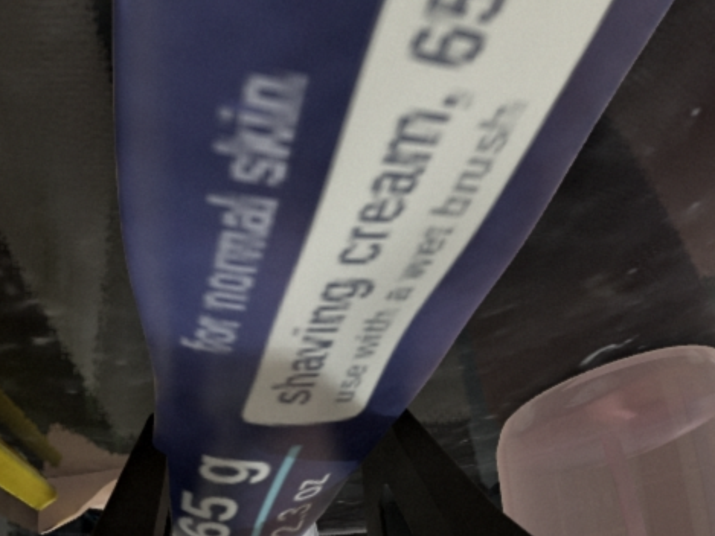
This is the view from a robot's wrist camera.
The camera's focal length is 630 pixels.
From the viewpoint of this photo, point (x=244, y=337) is 6 cm away.
The estimated depth of point (x=316, y=381) from the camera is 7 cm.
Point (x=438, y=244) is at a depth of 6 cm.
Measured point to point, point (x=258, y=253) and point (x=400, y=454) are 5 cm apart.
From where the picture was taken, point (x=258, y=396) is about 7 cm away.
